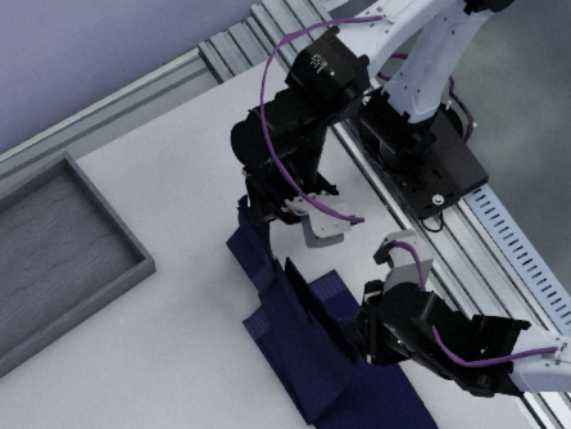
The spot at pixel (148, 4) is at a depth of 2.53m.
Relative to the camera, the spot at pixel (109, 410) sits at a depth of 2.43m.
In camera coordinates, the spot at pixel (507, 427) has a depth of 2.41m.
